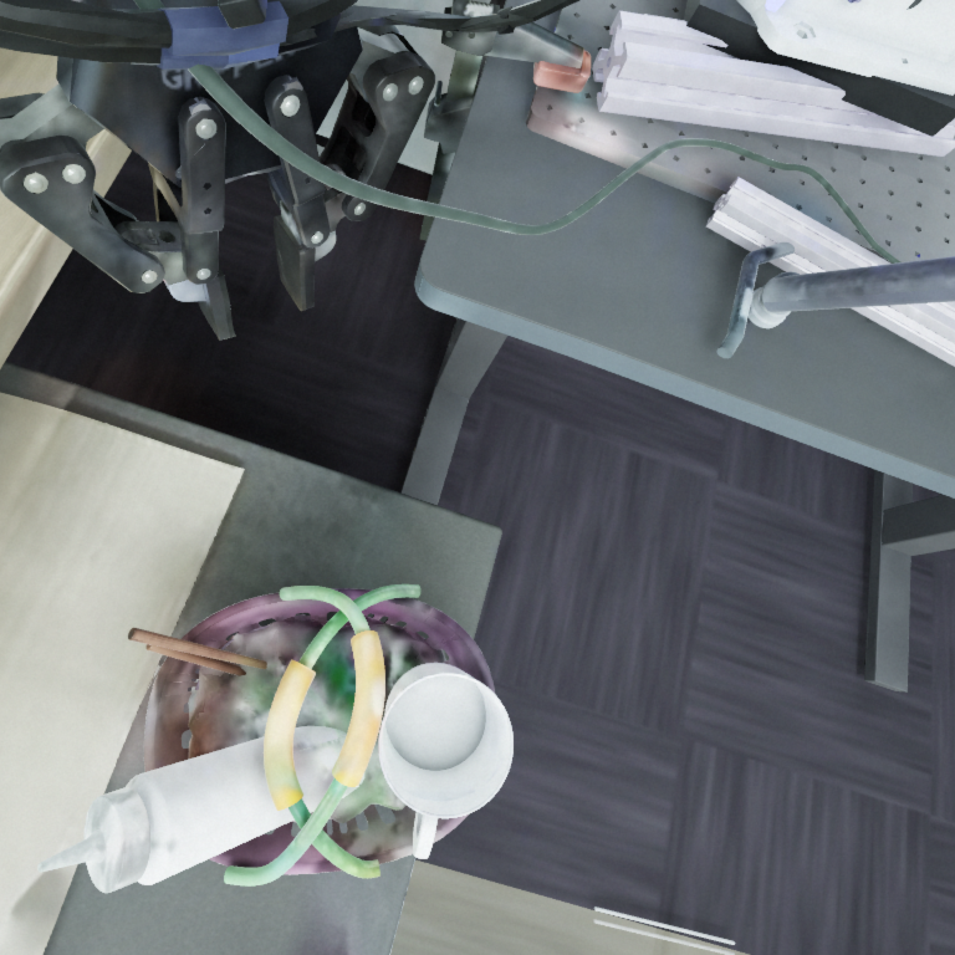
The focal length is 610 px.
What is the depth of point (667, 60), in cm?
40.8
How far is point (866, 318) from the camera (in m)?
0.45
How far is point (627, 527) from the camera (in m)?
1.17
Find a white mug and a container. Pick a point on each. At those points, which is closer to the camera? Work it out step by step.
White mug: at (442, 728), depth ≈ 38.8 cm
Container: at (266, 770), depth ≈ 32.7 cm
Comparison: 32.7 < 38.8
Closer to the camera: container
